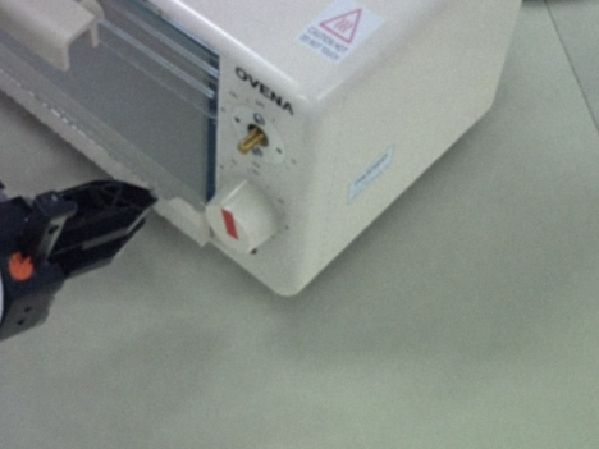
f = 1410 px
Q1. what depth is the point at 419,393 at
A) 20 centimetres
B) 38 centimetres
C) 72 centimetres
D) 134 centimetres
A1. C

Q2. Find the depth of the point at 347,430.
A) 22 centimetres
B) 70 centimetres
C) 39 centimetres
A2. B

Q3. What's the depth to the point at 9,201?
A) 62 centimetres
B) 41 centimetres
A3. A

